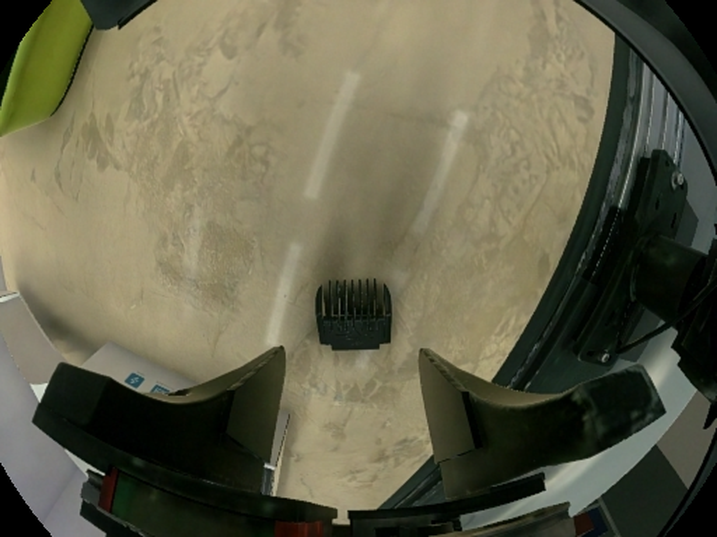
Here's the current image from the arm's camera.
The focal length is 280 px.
depth from camera for the black comb attachment @ (345, 325)
Answer in a sentence. -> The depth is 178 mm.
Give me the depth of point (308, 102). Tell me briefly. -> Estimated at 145 mm.
What's the distance between point (207, 378) and the black comb attachment @ (345, 325)? Tell me briefly. -> Around 149 mm, point to point.
how far away is point (496, 249) from point (55, 175)
Answer in a sentence. -> They're about 404 mm apart.
how far away is point (248, 455) from point (199, 84)
Answer in a sentence. -> I get 211 mm.
